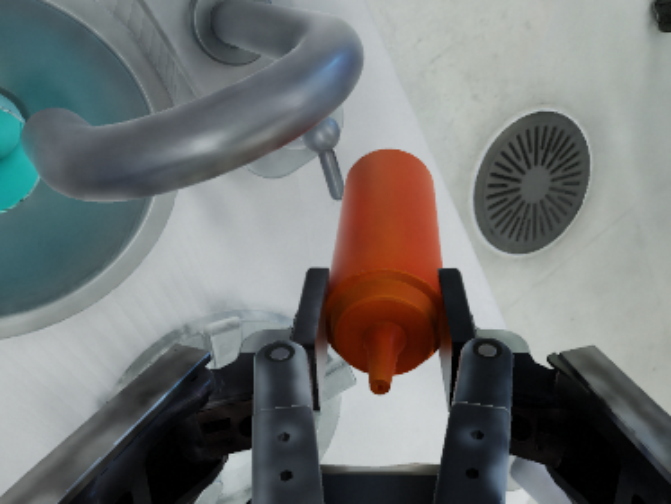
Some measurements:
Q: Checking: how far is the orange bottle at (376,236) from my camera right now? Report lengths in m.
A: Along the camera's viewing axis, the orange bottle at (376,236) is 0.194 m out.
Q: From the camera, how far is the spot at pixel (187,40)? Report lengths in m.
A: The range from the camera to the spot at pixel (187,40) is 0.288 m.
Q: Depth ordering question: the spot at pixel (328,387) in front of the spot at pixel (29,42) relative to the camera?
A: no
